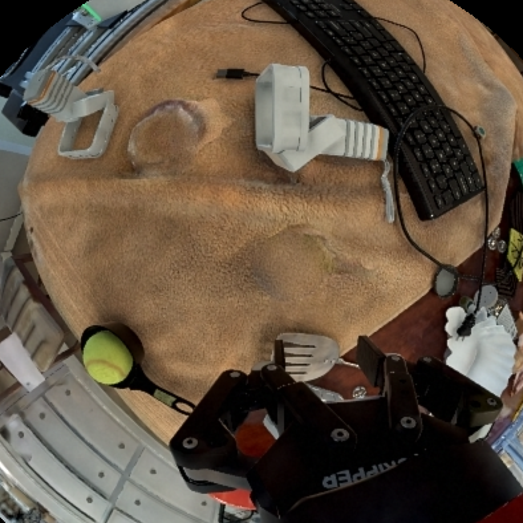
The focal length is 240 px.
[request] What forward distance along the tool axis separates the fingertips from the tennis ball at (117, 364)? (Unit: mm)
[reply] 37 mm from the fingertips.
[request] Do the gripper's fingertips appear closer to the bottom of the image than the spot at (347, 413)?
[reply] No.
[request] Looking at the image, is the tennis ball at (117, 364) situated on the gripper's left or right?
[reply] left
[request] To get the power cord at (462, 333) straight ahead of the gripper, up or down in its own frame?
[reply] Go down.
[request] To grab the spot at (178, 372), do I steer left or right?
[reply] Looks like left.
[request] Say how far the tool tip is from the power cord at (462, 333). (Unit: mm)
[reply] My estimate: 244 mm.
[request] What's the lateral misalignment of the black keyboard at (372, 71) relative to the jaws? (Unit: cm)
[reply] 7.9 cm right.
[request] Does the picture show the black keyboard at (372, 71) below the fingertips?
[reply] No.
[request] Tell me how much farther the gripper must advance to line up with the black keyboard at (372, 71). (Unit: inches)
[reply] Something like 2.8 in.
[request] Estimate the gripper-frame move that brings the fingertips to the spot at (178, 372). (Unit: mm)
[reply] Move 152 mm left, 82 mm down and 89 mm forward.
